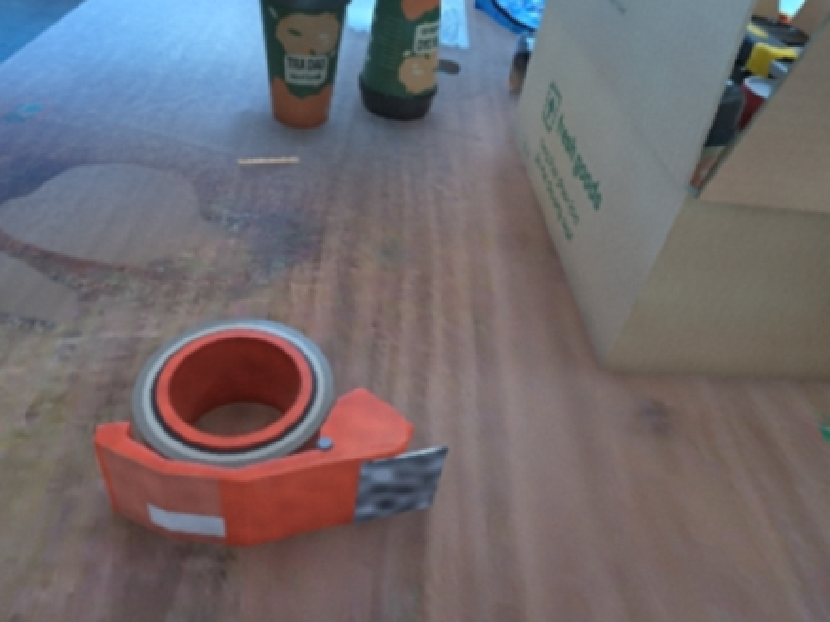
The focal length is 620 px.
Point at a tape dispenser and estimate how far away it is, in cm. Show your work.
Pixel: (208, 481)
Edge pixels: (98, 463), (383, 400)
Size in the image = √((383 − 98)² + (463 − 400)²) = 292 px
Actual size ≈ 12.5 cm
Distance from the camera = focal length × actual size / size in the image = 620 × 12.5 / 292 = 26.5 cm
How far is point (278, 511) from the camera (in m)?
0.278
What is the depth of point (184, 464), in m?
0.258
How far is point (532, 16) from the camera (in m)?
0.933
